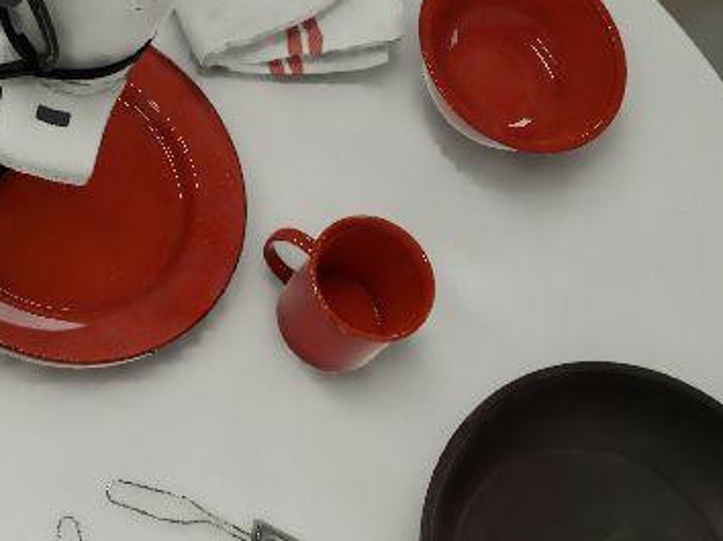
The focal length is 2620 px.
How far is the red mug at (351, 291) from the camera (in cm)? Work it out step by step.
Real size ≈ 11.2 cm
Edges: (275, 307), (432, 275)
Size in pixels = √((432 - 275)² + (307 - 275)²) = 160 px
Distance from the camera = focal length · real size / size in pixels = 2620 · 11.2 / 160 = 183.4 cm
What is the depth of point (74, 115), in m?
1.556
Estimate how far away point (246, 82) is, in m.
1.874
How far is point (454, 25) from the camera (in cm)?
193.9
